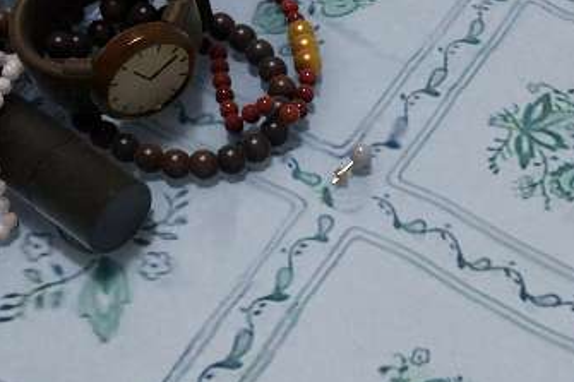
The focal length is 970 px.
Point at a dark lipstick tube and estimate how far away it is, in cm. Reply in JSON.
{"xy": [16, 146], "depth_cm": 23.7}
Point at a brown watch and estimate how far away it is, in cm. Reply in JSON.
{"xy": [172, 45], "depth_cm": 25.0}
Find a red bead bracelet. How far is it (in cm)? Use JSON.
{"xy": [302, 52], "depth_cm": 27.3}
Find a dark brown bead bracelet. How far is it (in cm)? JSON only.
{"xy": [125, 148], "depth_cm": 25.6}
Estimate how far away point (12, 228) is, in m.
0.247
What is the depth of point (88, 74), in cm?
24.4
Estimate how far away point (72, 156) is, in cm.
23.6
